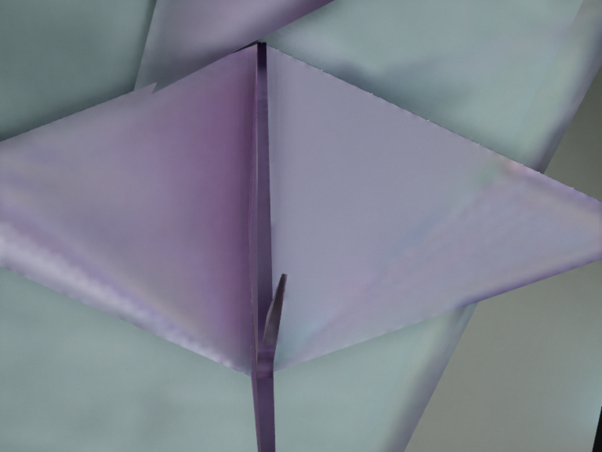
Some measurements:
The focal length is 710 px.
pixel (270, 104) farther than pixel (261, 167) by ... 0.032m
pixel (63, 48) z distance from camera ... 0.119m
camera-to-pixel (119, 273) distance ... 0.131m
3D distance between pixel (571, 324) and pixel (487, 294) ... 0.606m
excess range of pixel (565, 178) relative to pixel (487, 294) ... 0.507m
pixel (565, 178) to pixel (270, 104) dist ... 0.575m
